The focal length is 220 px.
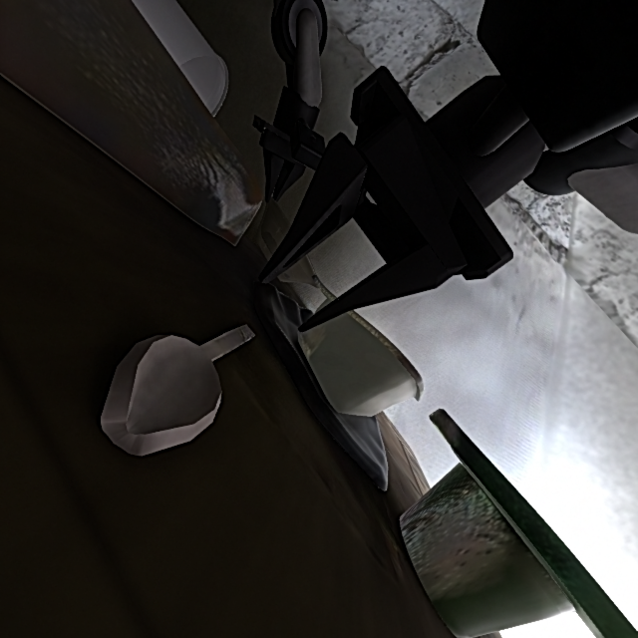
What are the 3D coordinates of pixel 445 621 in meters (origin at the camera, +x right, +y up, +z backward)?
(0.075, -0.180, -0.133)

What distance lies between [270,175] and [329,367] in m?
0.310

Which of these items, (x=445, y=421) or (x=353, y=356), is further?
(x=353, y=356)

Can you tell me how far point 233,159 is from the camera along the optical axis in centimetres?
20.2

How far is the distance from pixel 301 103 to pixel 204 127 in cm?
19.4

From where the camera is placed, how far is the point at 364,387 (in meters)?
0.192

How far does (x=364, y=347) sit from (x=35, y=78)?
0.847 feet

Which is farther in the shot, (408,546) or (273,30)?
(273,30)

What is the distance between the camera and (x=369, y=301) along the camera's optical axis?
0.111 m

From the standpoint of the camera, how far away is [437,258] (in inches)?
3.83

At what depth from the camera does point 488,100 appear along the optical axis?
3.82 inches

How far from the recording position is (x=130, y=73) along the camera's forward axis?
136 millimetres

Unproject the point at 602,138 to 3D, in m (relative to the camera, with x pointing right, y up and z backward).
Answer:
(0.131, 0.083, -0.103)

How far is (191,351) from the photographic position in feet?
0.300

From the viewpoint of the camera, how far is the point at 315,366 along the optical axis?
224mm

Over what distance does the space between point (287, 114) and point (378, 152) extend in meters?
0.304

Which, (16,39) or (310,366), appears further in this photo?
(310,366)
